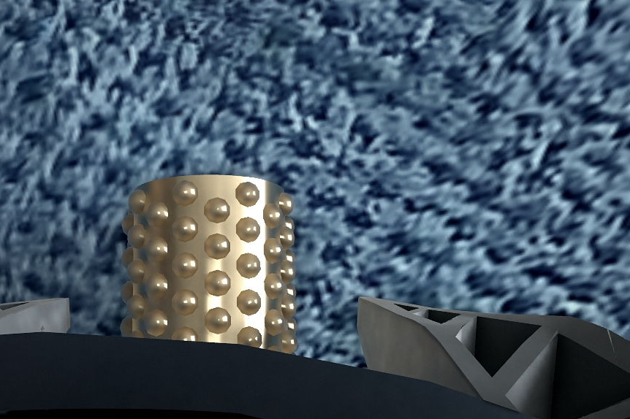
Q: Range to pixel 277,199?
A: About 5.0 inches.
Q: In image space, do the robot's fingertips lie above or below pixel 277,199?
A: Below.
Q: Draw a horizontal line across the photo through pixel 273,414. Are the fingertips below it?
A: No.
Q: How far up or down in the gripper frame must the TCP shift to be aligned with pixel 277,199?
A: 0.6 inches up.
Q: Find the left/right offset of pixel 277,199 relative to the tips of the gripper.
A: 0.4 inches right.
